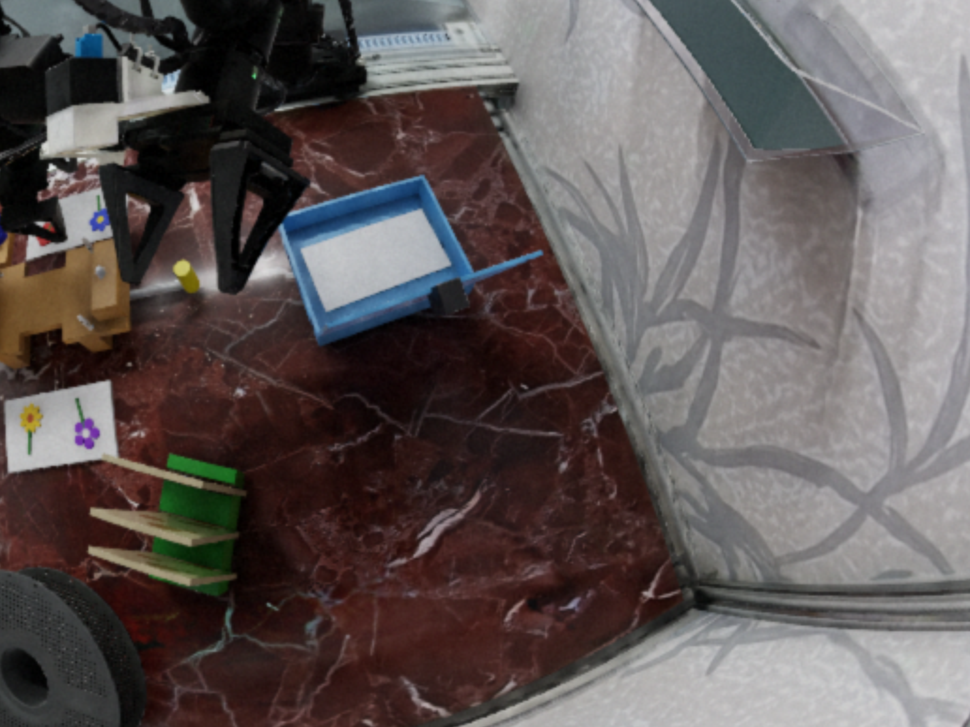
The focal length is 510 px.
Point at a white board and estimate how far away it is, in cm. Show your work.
Position in the image: (410, 254)
Opposite edges: (312, 281), (435, 235)
Size in the image = √((435 − 312)² + (281 − 235)²) = 131 px
Actual size ≈ 13.9 cm
Distance = focal length × actual size ÷ size in the image = 510 × 13.9 ÷ 131 = 54.1 cm
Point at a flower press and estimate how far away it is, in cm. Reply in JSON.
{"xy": [89, 273], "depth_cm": 41.1}
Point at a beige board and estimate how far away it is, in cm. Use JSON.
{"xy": [117, 517], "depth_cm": 25.5}
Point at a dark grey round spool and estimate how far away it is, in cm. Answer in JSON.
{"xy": [72, 707], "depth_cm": 23.9}
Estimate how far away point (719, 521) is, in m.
0.472
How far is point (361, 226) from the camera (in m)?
0.532
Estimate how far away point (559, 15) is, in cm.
54.8
